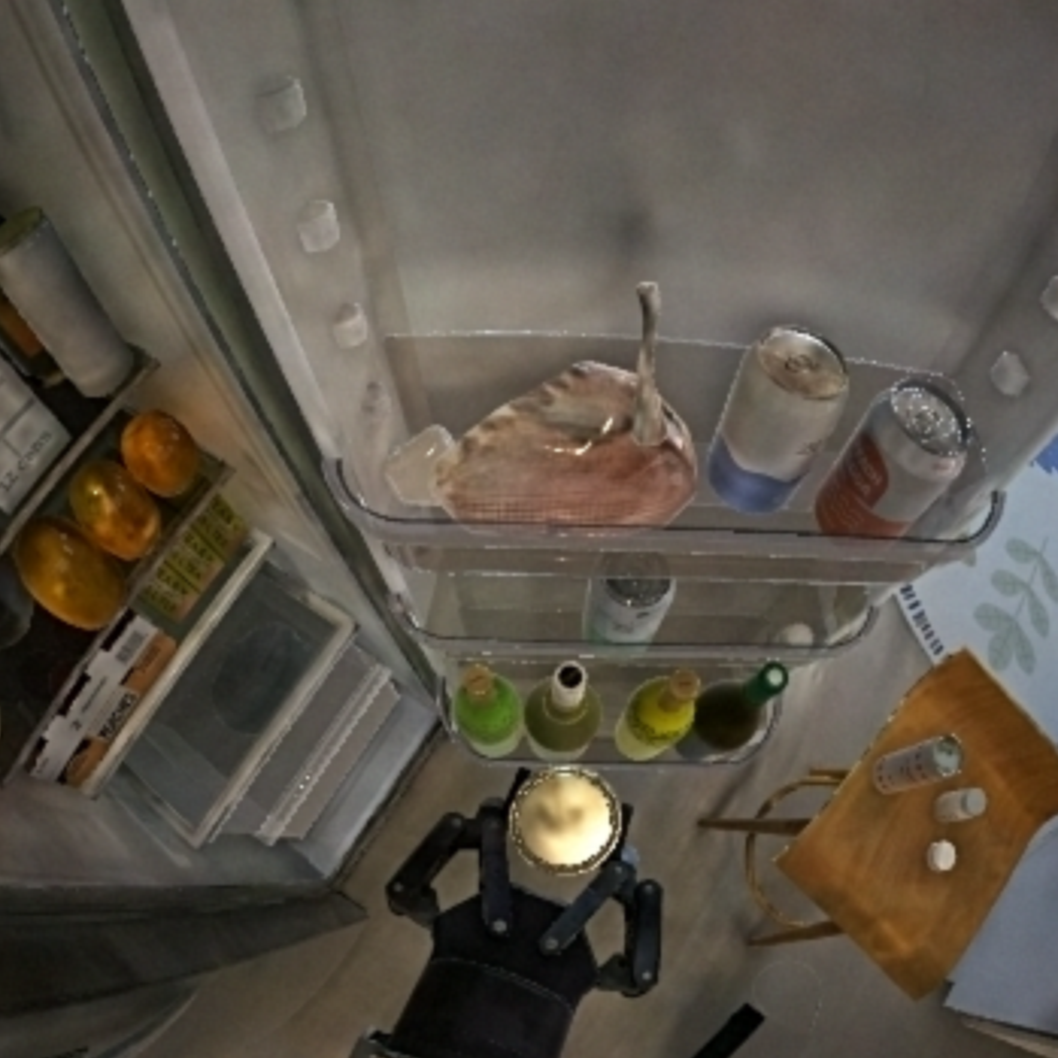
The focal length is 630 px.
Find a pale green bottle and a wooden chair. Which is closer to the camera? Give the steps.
Pale green bottle: pixel (568, 704), depth: about 56.9 cm
Wooden chair: pixel (1014, 762), depth: about 71.0 cm
Compare the depths: 56.9 < 71.0
Answer: pale green bottle
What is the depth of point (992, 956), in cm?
91.2
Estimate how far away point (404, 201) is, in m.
0.277
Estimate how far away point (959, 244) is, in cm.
24.5
